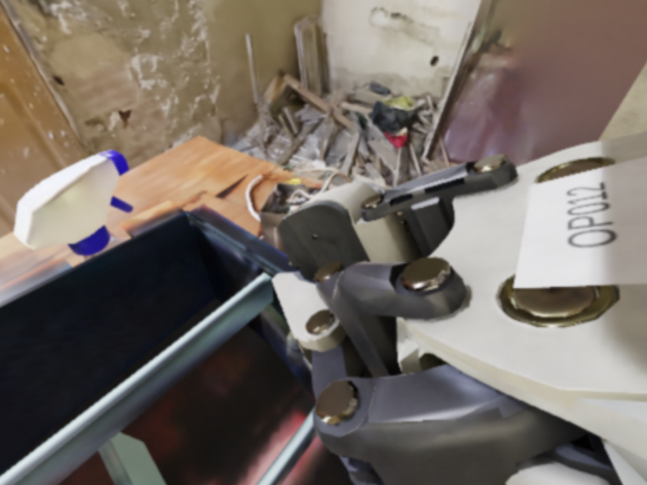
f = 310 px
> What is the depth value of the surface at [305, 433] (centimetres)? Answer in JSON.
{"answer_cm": 9.0}
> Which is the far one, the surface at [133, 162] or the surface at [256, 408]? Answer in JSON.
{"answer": "surface at [133, 162]"}
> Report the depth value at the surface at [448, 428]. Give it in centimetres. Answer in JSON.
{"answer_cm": 4.0}
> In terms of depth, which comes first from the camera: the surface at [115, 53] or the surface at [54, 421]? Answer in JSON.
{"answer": "surface at [54, 421]"}
